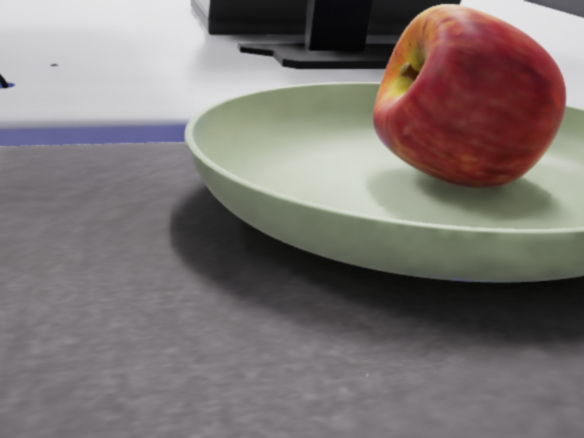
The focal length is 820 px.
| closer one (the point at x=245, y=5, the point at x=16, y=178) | the point at x=16, y=178 |
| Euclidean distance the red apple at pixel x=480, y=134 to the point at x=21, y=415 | 19 cm |
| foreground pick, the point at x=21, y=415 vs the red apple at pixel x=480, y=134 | the point at x=21, y=415 |
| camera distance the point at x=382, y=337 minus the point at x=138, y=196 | -10 cm |
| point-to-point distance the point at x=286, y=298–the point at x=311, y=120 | 16 cm |
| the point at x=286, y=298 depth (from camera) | 25 cm |
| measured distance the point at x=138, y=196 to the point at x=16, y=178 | 6 cm |
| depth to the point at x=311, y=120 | 39 cm |
